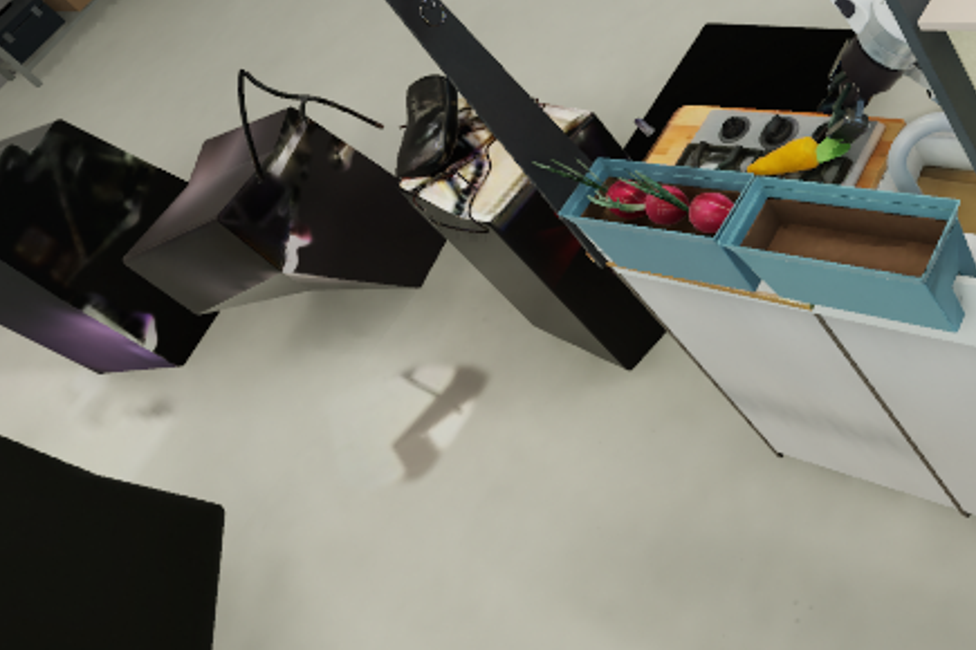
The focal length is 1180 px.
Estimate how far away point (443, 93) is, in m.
2.219
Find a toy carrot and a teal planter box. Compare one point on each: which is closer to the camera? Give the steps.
Toy carrot: pixel (804, 160), depth ≈ 148.8 cm
Teal planter box: pixel (844, 252), depth ≈ 128.7 cm
Compare the depths: 128.7 < 148.8
Closer: teal planter box
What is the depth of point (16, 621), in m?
1.914
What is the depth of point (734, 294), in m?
1.513
